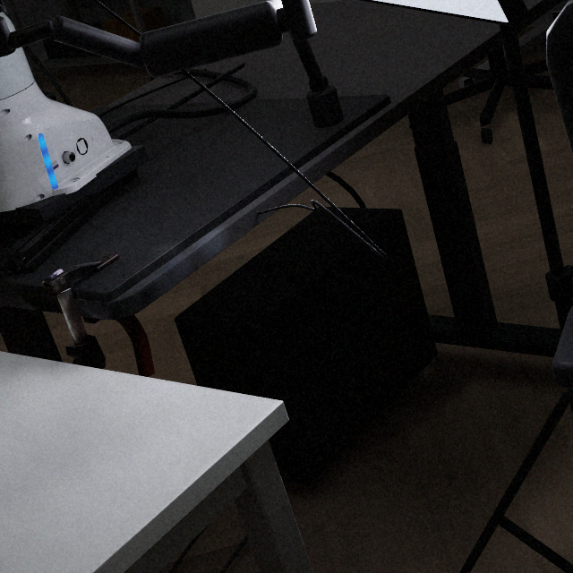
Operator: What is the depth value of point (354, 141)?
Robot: 1.62 meters
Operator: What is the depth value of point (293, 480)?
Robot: 2.26 meters
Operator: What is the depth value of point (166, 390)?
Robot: 1.22 meters
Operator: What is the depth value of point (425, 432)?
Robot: 2.38 meters
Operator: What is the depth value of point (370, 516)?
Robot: 2.18 meters
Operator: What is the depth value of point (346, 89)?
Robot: 1.84 meters
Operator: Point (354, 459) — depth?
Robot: 2.36 meters
